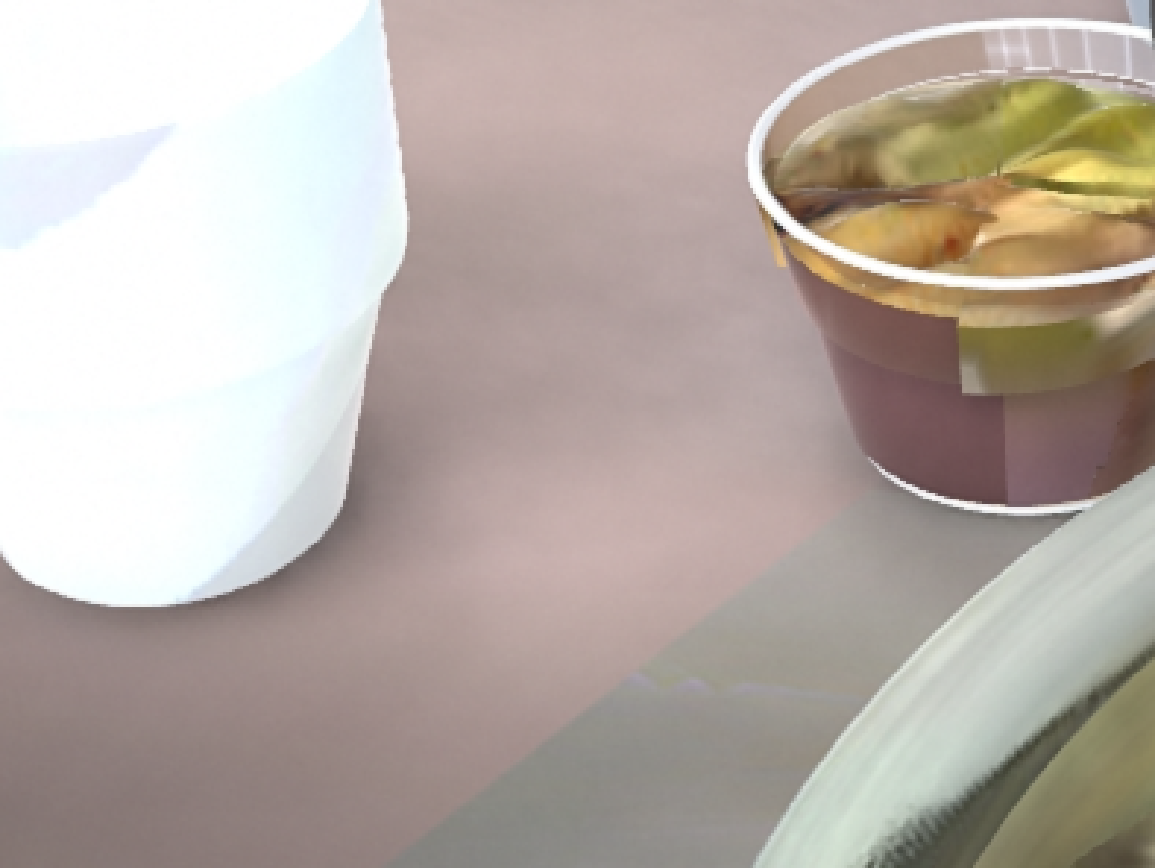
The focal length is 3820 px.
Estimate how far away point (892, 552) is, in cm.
100.7
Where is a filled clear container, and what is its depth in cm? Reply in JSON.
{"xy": [1045, 51], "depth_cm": 107.1}
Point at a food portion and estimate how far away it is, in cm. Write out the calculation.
Pixel: (968, 139)
Edges: (788, 148), (1002, 126)
Size in the image = √((1002 − 788)² + (148 − 126)²) = 215 px
True size ≈ 5.9 cm
Distance = focal length × true size / size in the image = 3820 × 5.9 / 215 = 104.8 cm
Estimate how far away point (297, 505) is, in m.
1.003
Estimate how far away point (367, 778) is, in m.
0.939
